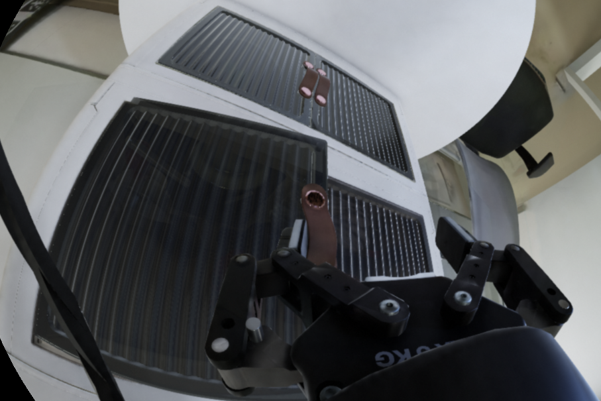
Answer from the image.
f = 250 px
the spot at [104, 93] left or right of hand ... left
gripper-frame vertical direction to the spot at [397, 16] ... up
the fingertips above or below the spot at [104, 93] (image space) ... below
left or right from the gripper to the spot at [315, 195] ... left
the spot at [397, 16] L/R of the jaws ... right
